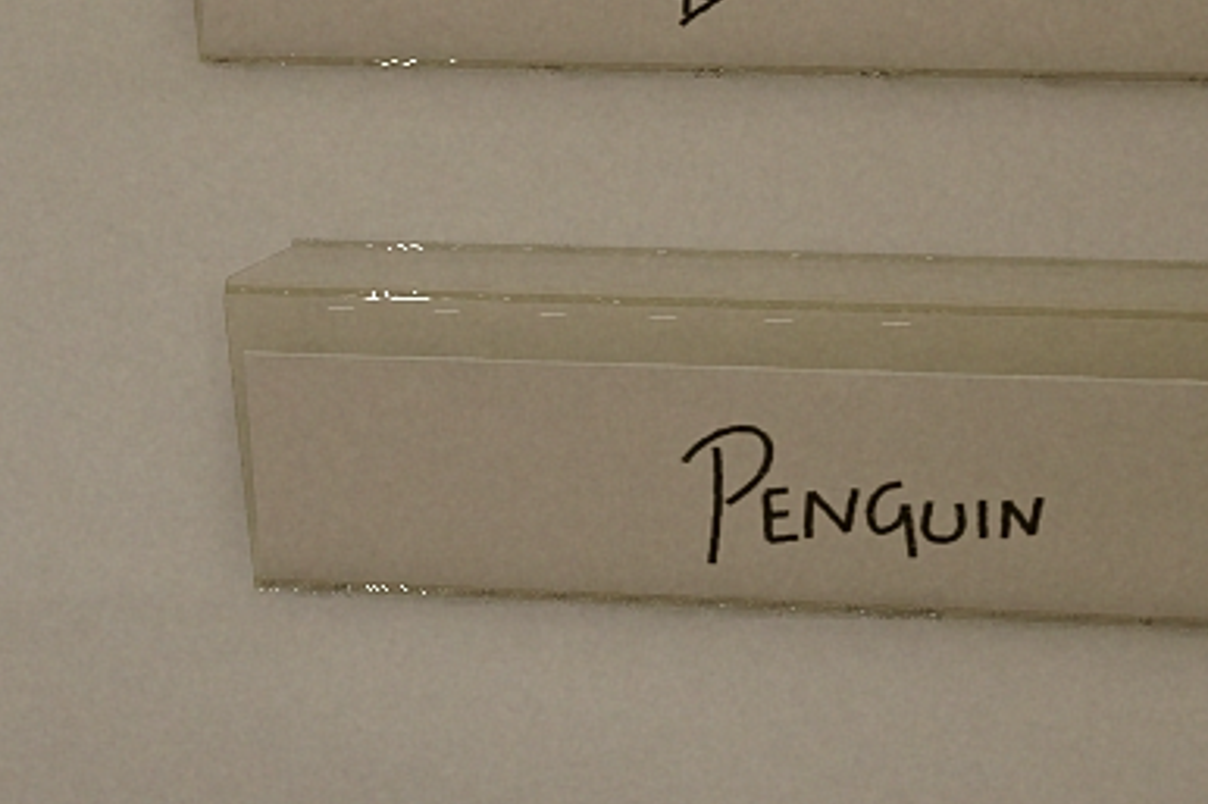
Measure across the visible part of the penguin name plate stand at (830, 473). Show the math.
Physical size ≈ 5.8 cm
Edges: (826, 612), (837, 253)
Size in pixels = √((837 - 826)² + (612 - 253)²) = 359 px
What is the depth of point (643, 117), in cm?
34.2
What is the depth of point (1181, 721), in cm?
28.6
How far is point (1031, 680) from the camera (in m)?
0.290
